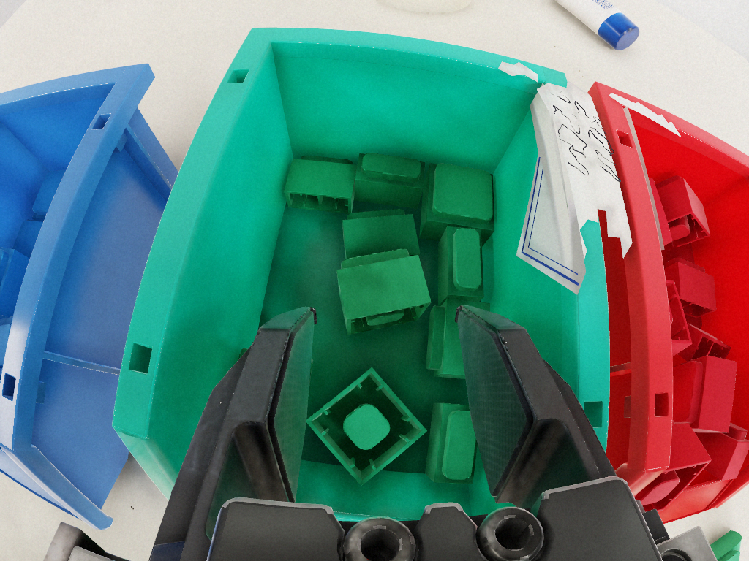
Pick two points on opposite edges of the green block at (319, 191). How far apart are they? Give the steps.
Physical size ≈ 2.6 cm
Edge pixels: (317, 210), (323, 157)
Size in pixels = sqrt((323 - 317)^2 + (210 - 157)^2) = 53 px
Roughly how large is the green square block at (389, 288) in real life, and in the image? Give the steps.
Physical size ≈ 3.1 cm
Edge pixels: (340, 298), (425, 281)
Size in pixels = sqrt((425 - 340)^2 + (298 - 281)^2) = 87 px
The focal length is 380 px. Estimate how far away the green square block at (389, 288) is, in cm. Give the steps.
Depth = focal length * physical size / size in pixels = 380 * 3.1 / 87 = 13.5 cm
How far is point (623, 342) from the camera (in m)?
0.104
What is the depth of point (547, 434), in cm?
5.5
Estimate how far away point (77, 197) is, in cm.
8.7
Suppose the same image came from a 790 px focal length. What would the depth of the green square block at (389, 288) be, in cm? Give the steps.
Depth = focal length * physical size / size in pixels = 790 * 3.1 / 87 = 28.1 cm
